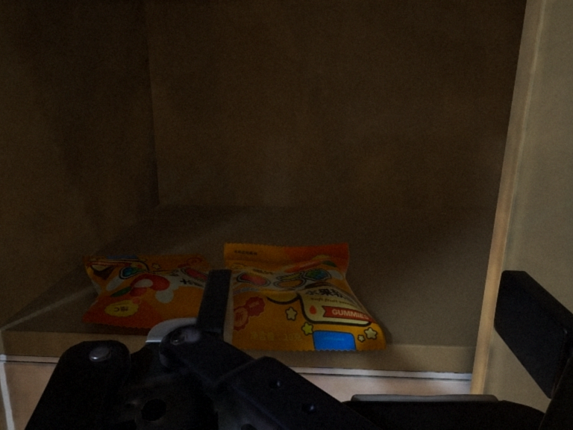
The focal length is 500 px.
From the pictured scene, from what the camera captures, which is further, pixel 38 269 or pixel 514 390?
pixel 38 269

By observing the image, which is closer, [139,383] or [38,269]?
[139,383]

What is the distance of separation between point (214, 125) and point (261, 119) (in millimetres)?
51

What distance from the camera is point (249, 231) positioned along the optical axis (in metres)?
0.465

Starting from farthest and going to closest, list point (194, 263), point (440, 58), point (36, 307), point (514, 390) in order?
point (440, 58)
point (194, 263)
point (36, 307)
point (514, 390)

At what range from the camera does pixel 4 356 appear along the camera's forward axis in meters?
0.289

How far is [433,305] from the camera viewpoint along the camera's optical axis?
1.027 ft

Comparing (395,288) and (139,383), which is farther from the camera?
(395,288)

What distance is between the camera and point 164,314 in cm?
28.5

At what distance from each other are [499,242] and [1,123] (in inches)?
10.93

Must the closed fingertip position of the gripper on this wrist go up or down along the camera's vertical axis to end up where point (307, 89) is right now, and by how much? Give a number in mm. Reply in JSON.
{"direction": "up", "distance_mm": 153}

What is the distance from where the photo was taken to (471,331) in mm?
281

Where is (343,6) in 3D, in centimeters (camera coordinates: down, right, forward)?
(-20.7, 5.7, 49.3)

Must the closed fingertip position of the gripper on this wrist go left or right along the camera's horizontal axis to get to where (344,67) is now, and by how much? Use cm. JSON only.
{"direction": "right", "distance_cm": 3.4}

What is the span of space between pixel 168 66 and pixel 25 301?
29.9cm

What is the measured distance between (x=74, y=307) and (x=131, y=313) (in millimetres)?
56

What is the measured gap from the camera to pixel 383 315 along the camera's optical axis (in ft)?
0.986

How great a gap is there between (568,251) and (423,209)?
31.5 cm

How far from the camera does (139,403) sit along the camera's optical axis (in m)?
0.107

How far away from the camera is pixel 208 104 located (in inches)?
20.86

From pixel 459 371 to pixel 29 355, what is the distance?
0.798ft

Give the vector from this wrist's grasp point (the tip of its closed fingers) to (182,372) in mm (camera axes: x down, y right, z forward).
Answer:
(10, -47, -69)

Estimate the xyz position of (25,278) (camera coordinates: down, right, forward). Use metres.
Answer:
(0.040, -0.164, 0.313)

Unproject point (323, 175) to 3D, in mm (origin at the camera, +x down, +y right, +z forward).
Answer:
(-43, 40, 541)

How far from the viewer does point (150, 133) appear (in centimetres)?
52.9

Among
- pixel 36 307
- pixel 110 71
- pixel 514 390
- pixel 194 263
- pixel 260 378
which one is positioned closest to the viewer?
pixel 260 378

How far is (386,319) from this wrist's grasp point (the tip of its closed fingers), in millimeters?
132
